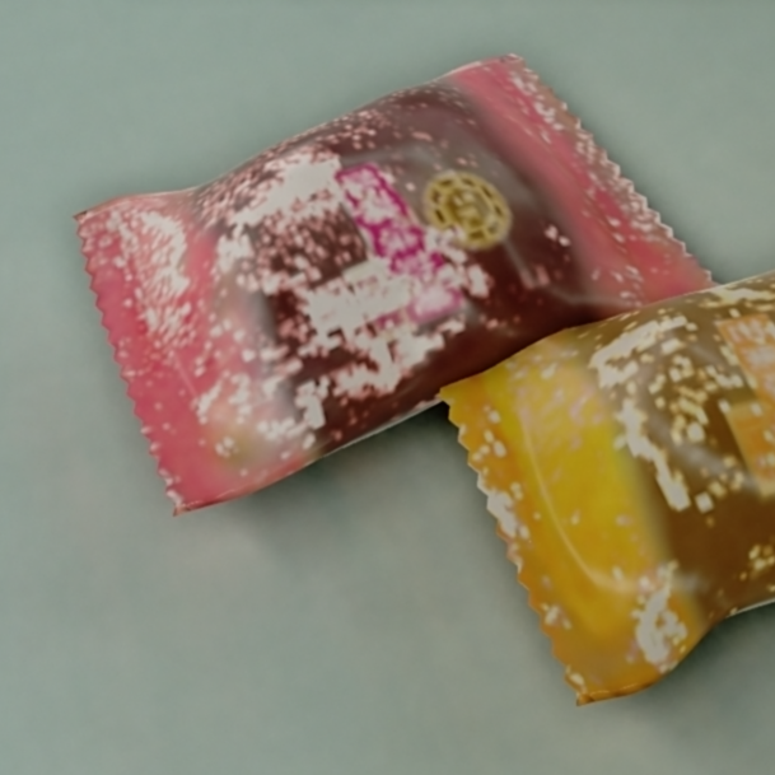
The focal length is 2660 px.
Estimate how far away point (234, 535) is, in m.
0.339
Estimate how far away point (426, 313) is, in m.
0.325
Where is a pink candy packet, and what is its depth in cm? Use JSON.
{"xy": [424, 295], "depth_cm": 32.5}
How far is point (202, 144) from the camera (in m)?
0.374
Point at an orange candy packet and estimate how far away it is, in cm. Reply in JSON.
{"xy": [687, 428], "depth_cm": 30.3}
